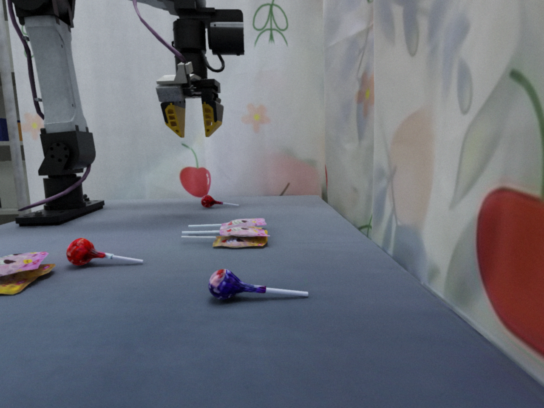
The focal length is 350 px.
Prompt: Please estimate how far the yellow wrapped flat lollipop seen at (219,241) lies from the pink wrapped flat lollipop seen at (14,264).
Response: around 20.4 cm

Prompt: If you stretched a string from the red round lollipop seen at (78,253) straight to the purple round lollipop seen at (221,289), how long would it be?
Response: around 18.1 cm

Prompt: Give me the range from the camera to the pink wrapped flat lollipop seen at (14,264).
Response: around 31.7 cm

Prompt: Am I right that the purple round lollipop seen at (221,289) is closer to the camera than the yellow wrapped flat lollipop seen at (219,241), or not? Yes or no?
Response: yes

